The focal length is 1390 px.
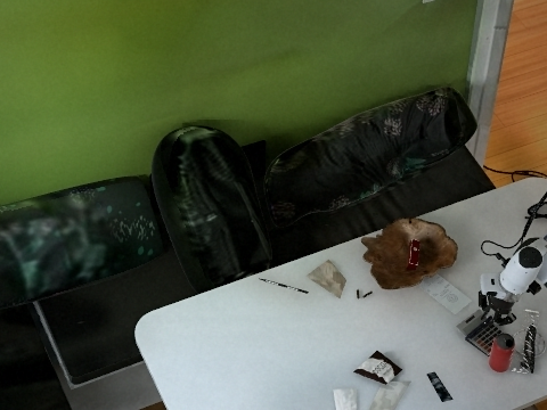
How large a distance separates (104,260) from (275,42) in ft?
2.97

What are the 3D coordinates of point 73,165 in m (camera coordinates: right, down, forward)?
(-0.653, -0.128, 4.526)

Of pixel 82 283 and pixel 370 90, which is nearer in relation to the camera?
pixel 82 283

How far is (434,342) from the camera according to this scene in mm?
4212

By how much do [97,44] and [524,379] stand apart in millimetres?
1625

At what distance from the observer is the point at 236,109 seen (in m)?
4.66

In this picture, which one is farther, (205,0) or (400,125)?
(400,125)

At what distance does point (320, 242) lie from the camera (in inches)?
187.03

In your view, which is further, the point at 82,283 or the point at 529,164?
the point at 529,164

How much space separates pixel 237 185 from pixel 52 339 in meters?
0.78

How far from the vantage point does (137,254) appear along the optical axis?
15.112 ft

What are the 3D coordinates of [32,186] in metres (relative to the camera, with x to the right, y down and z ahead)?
(-0.786, -0.061, 4.515)

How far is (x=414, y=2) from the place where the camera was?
4648mm

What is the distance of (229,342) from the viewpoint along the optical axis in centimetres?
419.1

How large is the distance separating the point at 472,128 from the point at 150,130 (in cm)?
119.0

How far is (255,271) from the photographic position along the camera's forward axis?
4.48 meters

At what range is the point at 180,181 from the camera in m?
4.43
